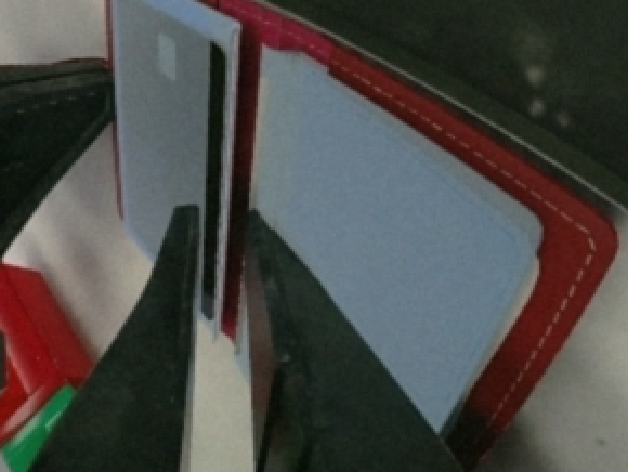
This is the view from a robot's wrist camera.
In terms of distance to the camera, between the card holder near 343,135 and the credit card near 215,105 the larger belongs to the credit card.
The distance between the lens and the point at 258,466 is five inches.
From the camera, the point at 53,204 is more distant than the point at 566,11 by nine inches.
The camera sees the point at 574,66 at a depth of three inches.
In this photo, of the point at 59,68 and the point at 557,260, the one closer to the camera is the point at 557,260.
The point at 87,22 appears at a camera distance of seven inches.
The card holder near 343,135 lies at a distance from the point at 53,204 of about ten inches.
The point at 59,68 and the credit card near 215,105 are three inches apart.
